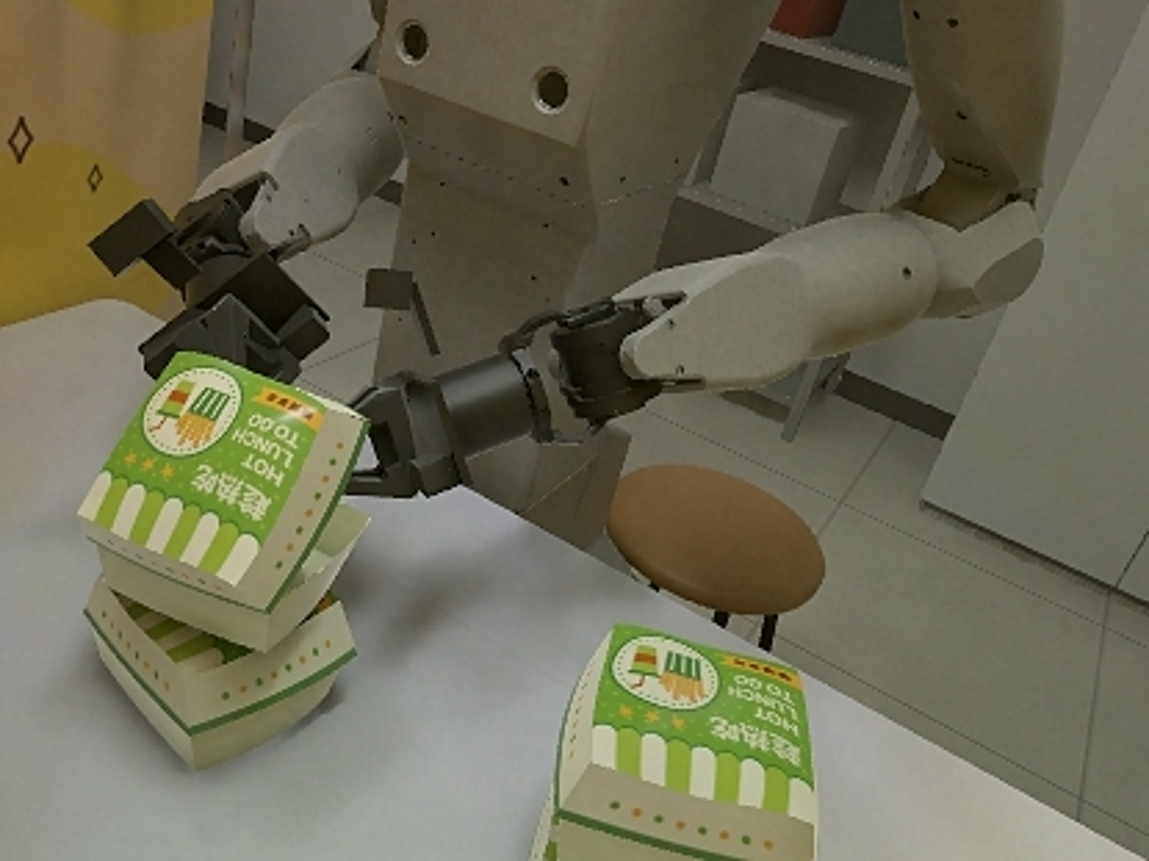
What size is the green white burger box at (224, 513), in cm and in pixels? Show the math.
Actual span ≈ 14.5 cm
Endpoints: (173, 617), (289, 385)
Span in pixels = √((289 - 173)² + (617 - 385)²) = 259 px
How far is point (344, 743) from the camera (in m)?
0.622
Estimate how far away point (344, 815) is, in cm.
57.9
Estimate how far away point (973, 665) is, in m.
2.045
